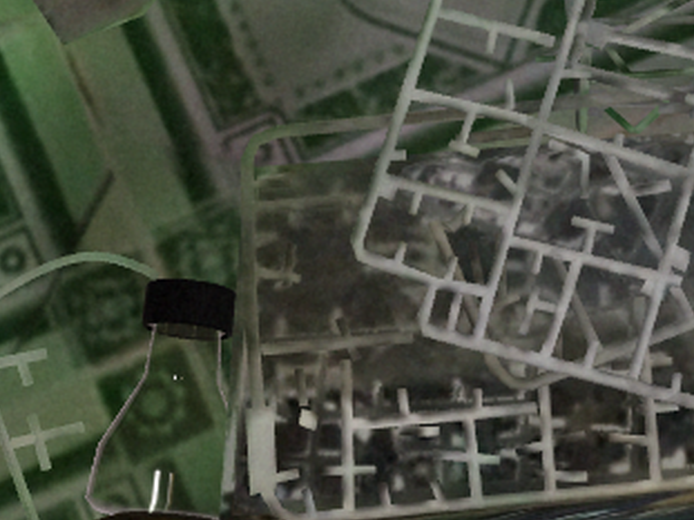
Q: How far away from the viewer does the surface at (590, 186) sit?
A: 92.0 cm, roughly.
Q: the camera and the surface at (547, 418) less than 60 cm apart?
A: No
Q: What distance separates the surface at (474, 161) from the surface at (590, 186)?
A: About 4.4 cm apart.
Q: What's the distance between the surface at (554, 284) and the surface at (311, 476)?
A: Somewhere around 11.4 cm.
